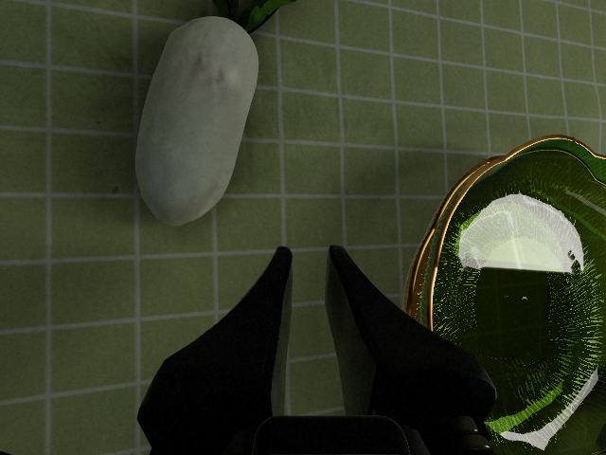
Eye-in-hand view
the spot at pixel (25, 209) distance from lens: 17 cm
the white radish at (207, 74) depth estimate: 15 cm
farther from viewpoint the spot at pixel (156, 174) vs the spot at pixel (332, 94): The spot at pixel (332, 94)
